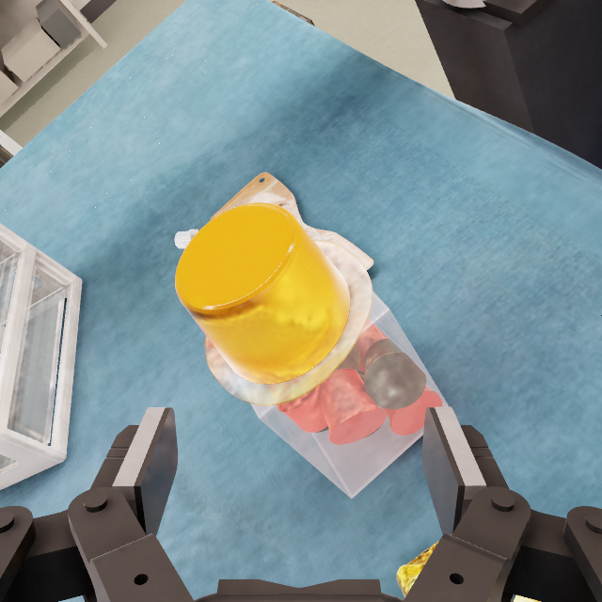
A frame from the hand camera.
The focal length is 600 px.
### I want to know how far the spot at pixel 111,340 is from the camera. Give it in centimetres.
Close to 56.2cm.

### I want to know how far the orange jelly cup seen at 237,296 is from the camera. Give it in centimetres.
Close to 24.6cm.

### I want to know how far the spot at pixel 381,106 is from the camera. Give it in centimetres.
Close to 54.1cm.

